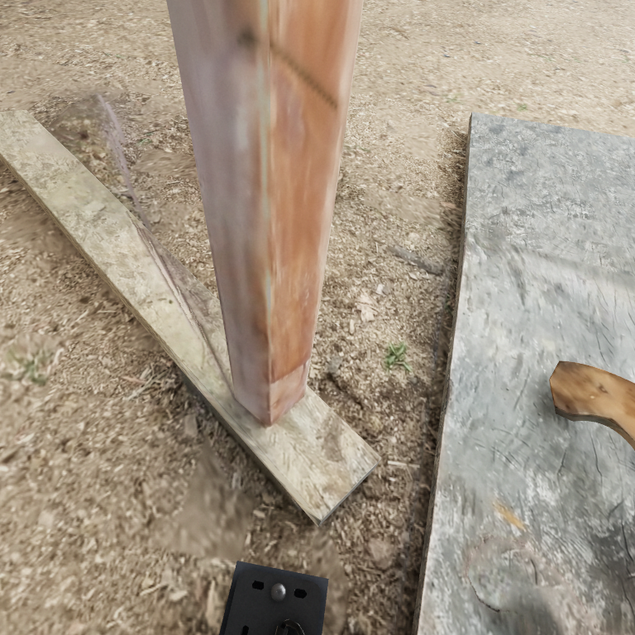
Input: Is the spot at [155, 50] out past 2000 mm from the camera? Answer in JSON.
Output: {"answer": false}
Input: Give me the depth of the pale wooden board @ [316, 436]. Use millimetres. Answer in JSON.
Output: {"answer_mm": 424}
Input: I want to know how far the reddish brown wooden post @ [271, 241] is from the camera. Use millimetres. Answer in JSON.
Output: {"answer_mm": 221}
Input: I'd like the distance from the camera to the spot at [245, 618]. Use millimetres. Answer in JSON.
Output: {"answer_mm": 327}
Input: In this image, which is closer: the spot at [33, 30] or the spot at [285, 483]? Answer in JSON.
Output: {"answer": "spot at [285, 483]"}
